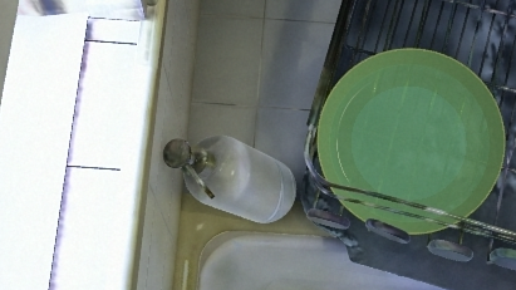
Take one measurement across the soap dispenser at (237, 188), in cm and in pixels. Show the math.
Physical size ≈ 6.7 cm
Opposite edges: (227, 211), (256, 149)
Apparent size = √((256 − 227)² + (211 − 149)²) = 68 px
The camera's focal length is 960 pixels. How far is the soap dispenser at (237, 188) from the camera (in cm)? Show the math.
Distance from the camera = focal length × physical size ÷ apparent size = 960 × 6.7 ÷ 68 = 94.6 cm
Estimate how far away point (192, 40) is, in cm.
104.6
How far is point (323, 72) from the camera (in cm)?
95.6
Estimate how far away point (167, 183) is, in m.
0.904
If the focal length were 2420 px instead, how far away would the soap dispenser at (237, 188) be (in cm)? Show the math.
Distance from the camera = focal length × physical size ÷ apparent size = 2420 × 6.7 ÷ 68 = 238.4 cm
